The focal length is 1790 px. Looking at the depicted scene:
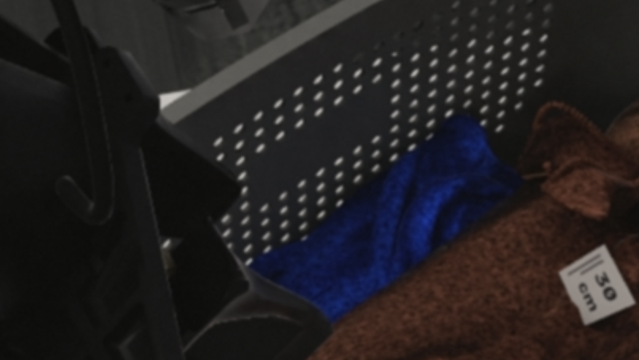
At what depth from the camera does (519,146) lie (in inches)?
33.78

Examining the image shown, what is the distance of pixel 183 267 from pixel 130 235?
0.96 inches

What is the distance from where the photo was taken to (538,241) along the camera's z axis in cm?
73.6

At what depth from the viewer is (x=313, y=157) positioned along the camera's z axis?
2.490 ft

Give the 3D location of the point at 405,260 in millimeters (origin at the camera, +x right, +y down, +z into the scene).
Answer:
(36, 34, 759)

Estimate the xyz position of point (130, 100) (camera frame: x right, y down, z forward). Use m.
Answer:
(-0.042, -0.018, 0.403)

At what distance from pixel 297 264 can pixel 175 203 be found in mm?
297

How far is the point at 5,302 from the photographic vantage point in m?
0.396

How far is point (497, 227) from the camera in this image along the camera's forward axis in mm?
741

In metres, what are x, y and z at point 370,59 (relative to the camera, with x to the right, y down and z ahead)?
(0.021, -0.050, 0.737)

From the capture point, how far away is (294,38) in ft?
2.302

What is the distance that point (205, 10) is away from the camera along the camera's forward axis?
1.180 ft

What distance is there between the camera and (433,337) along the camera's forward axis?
68.9cm

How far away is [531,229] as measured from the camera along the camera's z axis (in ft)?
2.421
